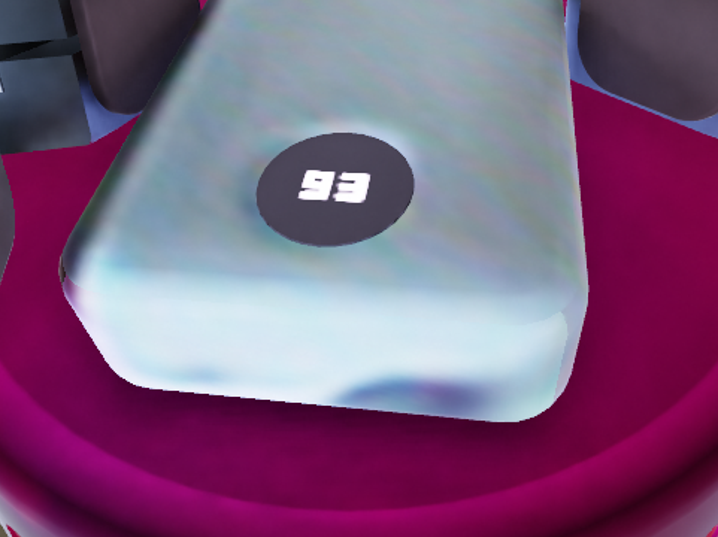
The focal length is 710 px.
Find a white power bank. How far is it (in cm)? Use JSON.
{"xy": [445, 242], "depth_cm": 8.7}
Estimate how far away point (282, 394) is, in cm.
9.5
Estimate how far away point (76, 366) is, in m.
0.12
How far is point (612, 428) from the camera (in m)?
0.11
